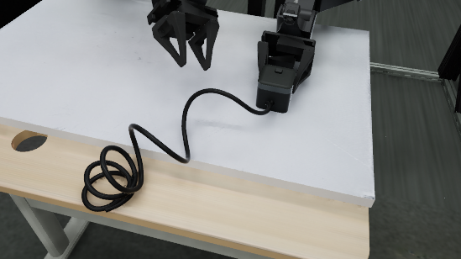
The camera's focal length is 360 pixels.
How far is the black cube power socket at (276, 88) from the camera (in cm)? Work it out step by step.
True size: about 6.1 cm
Opposite edges: (257, 85), (292, 92)
Size in the image = sqrt((292 - 257)^2 + (92 - 85)^2) = 36 px
Distance from the camera = focal length * true size / size in the image = 360 * 6.1 / 36 = 61.0 cm
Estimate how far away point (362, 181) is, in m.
0.538
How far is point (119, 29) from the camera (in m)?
0.815
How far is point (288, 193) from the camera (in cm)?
53.9
